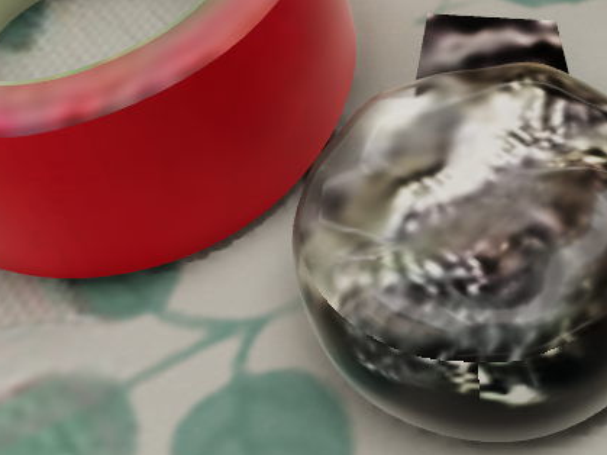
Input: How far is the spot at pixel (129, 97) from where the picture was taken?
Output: 22.3cm
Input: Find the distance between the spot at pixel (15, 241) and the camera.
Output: 25.1cm
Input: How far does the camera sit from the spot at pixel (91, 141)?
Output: 22.6cm
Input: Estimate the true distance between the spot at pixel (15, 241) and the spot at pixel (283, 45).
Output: 6.2cm
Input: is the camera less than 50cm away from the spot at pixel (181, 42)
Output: yep
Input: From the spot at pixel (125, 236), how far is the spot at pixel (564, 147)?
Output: 8.1cm
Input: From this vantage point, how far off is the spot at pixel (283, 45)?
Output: 23.8cm
